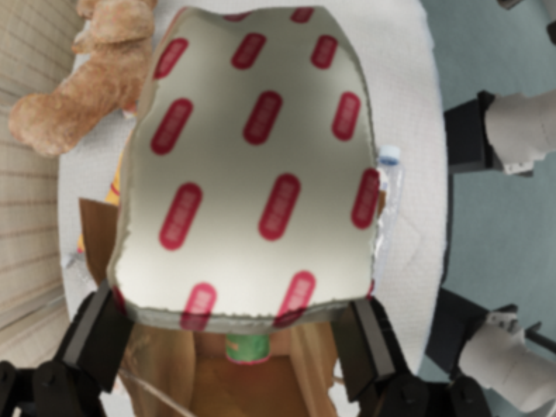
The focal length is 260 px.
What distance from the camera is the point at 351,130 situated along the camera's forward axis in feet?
0.27

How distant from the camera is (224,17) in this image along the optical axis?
0.09m

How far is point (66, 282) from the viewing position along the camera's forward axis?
0.35 metres

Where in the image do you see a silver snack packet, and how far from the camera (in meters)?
(203,183), 0.073 meters

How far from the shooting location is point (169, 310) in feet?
0.22

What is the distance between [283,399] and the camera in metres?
0.28

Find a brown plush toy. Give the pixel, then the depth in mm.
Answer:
(49, 124), 212 mm

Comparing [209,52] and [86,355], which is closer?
[86,355]

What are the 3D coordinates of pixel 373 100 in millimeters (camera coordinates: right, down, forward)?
(167, -182, 399)

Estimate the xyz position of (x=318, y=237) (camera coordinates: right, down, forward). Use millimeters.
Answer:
(12, 9, 76)

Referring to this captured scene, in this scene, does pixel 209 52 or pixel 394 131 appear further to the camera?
pixel 394 131

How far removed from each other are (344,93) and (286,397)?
35.7 cm

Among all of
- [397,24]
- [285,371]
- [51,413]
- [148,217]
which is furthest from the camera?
[397,24]

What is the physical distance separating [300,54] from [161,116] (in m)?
0.06

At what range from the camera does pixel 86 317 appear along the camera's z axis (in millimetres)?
59

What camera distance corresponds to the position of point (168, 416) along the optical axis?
0.560 feet

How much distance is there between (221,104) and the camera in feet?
0.25

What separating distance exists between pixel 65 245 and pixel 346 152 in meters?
0.49

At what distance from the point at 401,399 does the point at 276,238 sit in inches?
2.20
